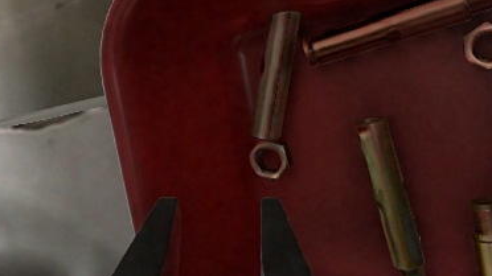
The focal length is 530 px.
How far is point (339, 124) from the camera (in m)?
0.158
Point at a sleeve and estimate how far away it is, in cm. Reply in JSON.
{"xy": [263, 118], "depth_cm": 15.5}
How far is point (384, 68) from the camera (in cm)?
15.3
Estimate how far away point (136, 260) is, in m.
0.101
